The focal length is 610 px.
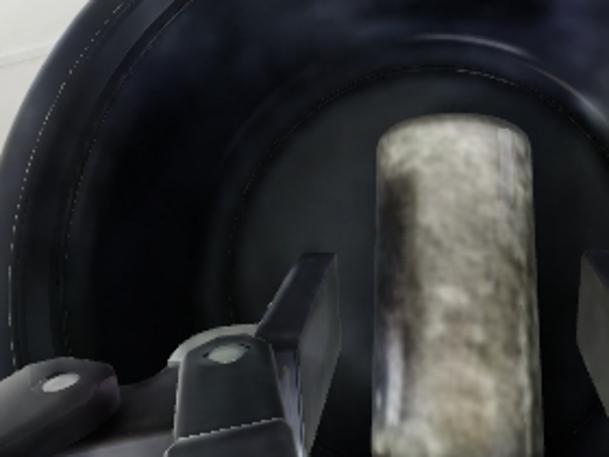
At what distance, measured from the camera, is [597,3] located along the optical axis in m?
0.136

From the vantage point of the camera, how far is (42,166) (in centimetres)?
13.4

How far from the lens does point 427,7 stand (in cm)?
16.3

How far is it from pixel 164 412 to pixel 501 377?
0.068m

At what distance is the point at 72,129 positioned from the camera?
136mm

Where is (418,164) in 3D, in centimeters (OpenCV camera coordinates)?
(2.5, -1.4, 13.2)

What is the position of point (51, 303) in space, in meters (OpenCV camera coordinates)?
(-0.047, 0.014, 0.133)

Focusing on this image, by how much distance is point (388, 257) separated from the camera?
13.5 cm

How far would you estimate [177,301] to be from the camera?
170 millimetres

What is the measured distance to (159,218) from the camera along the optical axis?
167 mm

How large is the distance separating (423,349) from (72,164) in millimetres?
81

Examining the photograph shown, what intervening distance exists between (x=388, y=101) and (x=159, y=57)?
0.063 metres

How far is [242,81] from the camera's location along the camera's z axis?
0.170m

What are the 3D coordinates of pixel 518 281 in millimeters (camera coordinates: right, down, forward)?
(46, 12, 126)

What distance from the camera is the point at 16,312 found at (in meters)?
0.129

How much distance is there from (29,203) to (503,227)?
9.4 centimetres
